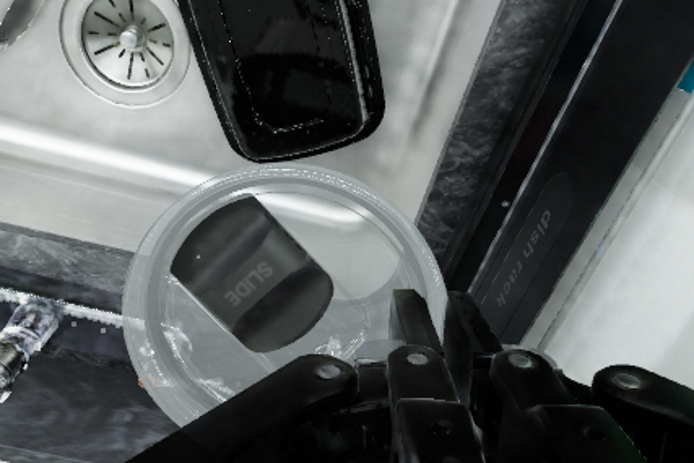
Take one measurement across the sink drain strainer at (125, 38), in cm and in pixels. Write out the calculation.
Real span ≈ 8.1 cm
Endpoints: (82, 38), (173, 38)
Apparent span = 173 − 82 = 91 px
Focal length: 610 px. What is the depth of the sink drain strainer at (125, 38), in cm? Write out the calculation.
Depth = focal length × real span / apparent span = 610 × 8.1 / 91 = 54.3 cm
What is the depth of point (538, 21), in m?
0.38
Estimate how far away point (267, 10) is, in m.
0.47
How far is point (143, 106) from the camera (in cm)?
57.1
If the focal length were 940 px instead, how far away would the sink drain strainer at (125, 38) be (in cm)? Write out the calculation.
Depth = focal length × real span / apparent span = 940 × 8.1 / 91 = 83.7 cm
